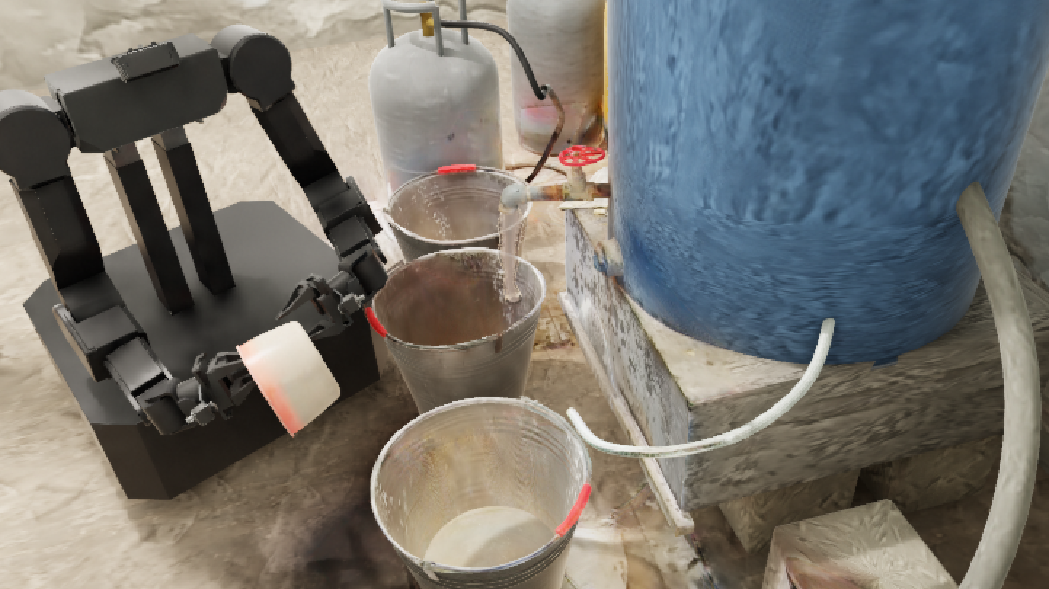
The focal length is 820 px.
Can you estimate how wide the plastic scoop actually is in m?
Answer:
About 0.10 meters.
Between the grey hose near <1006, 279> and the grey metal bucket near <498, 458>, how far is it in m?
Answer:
About 0.83 meters.
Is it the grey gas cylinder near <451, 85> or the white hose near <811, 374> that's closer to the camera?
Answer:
The white hose.
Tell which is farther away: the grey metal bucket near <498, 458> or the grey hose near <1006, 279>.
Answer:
The grey metal bucket.
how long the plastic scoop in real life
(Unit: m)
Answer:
About 0.15 meters.
